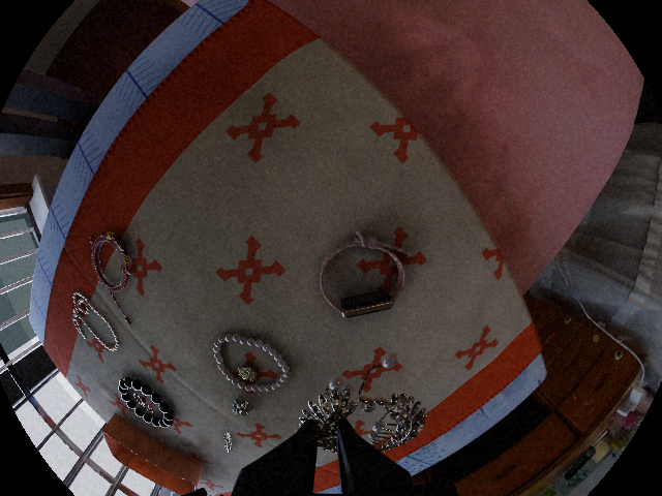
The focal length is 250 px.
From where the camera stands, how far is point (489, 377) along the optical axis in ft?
0.774

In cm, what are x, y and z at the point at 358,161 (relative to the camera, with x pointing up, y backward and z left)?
(6.7, -18.2, -2.1)

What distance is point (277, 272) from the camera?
19.6cm

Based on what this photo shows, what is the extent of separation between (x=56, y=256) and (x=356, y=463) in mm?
407

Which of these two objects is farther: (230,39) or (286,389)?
(286,389)

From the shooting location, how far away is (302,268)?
0.197 metres

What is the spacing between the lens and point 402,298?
206mm

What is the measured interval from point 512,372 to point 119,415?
2.032 ft

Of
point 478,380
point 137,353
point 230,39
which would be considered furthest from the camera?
point 478,380

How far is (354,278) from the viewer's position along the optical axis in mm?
200

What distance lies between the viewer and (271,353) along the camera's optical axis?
204 millimetres

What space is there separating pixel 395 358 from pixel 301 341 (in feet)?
0.394

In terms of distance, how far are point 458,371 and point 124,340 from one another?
0.394 metres

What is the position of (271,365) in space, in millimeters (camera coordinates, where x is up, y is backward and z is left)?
(-114, -215, 58)

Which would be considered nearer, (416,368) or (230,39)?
(230,39)

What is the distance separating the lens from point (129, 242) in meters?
0.185

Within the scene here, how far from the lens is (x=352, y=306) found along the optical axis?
181 mm
